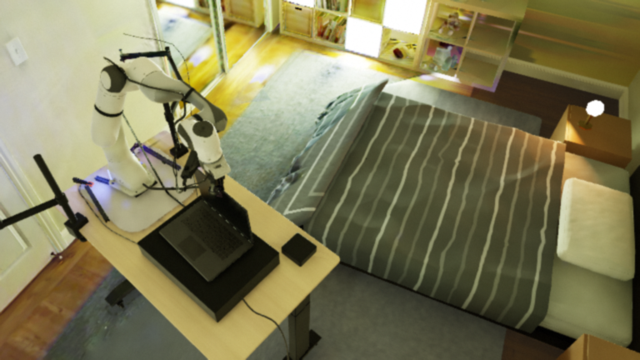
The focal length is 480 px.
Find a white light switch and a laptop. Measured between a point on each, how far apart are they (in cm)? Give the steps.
White light switch: at (12, 52), depth ≈ 233.8 cm
Laptop: at (223, 241), depth ≈ 196.6 cm
Offset in the image plane ≈ 142.0 cm
Depth offset = 233.8 − 196.6 = 37.2 cm
Distance = √(offset in the image plane² + depth offset²) = √(142.0² + 37.2²) = 146.8 cm
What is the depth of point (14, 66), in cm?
237.9
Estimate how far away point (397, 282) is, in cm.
286.4
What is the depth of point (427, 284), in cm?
274.5
